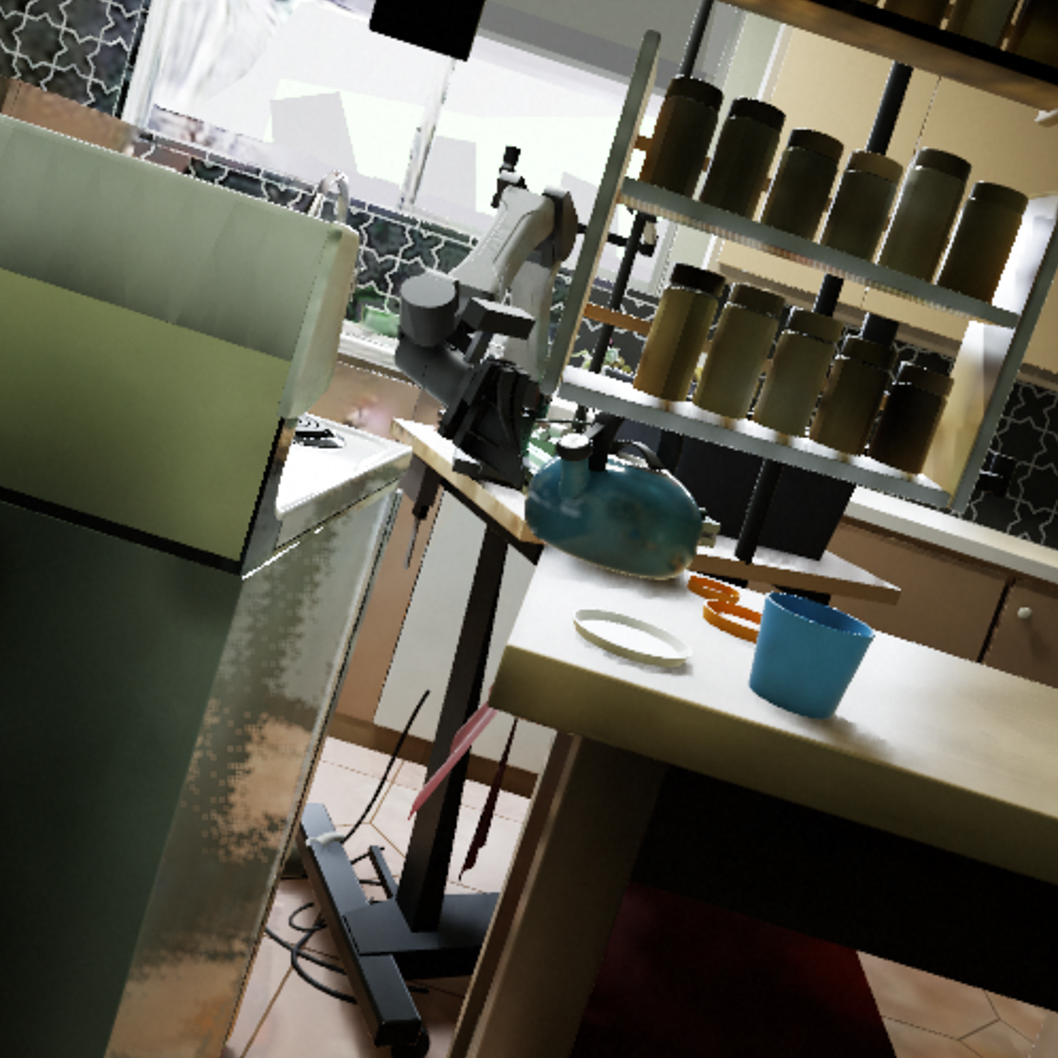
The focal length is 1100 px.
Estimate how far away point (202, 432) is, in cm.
84.1
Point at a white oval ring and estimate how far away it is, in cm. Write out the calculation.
Pixel: (661, 646)
Edge pixels: (573, 619), (688, 657)
Span in the image = √((688 - 573)² + (657 - 619)²) = 121 px
Physical span ≈ 9.8 cm
Depth = focal length × physical span / span in the image = 1100 × 9.8 / 121 = 89.1 cm
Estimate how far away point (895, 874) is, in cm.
84.8
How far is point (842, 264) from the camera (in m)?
0.728
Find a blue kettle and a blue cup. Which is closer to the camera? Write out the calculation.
Blue kettle: pixel (587, 527), depth ≈ 113.5 cm
Blue cup: pixel (795, 646), depth ≈ 84.4 cm
Depths: 84.4 < 113.5
Closer to the camera: blue cup
